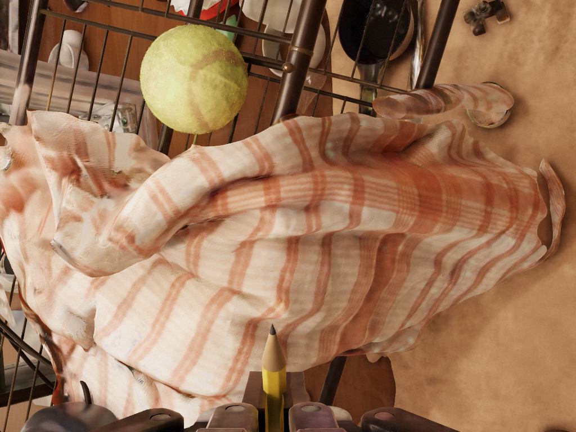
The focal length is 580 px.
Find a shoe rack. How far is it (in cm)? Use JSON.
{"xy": [299, 40], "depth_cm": 33.1}
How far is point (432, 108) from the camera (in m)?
0.442
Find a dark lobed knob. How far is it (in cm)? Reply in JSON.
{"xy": [477, 18], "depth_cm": 57.8}
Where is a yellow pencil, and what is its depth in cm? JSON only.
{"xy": [277, 372], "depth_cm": 16.3}
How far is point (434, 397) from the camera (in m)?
0.609
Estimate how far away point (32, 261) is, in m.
0.432
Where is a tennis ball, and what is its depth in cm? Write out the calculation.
Location: (201, 63)
Edges: (194, 24), (194, 134)
Size in pixels = 134 - 24 = 110 px
Actual size: about 6.3 cm
Distance = focal length * actual size / size in pixels = 580 * 6.3 / 110 = 33.2 cm
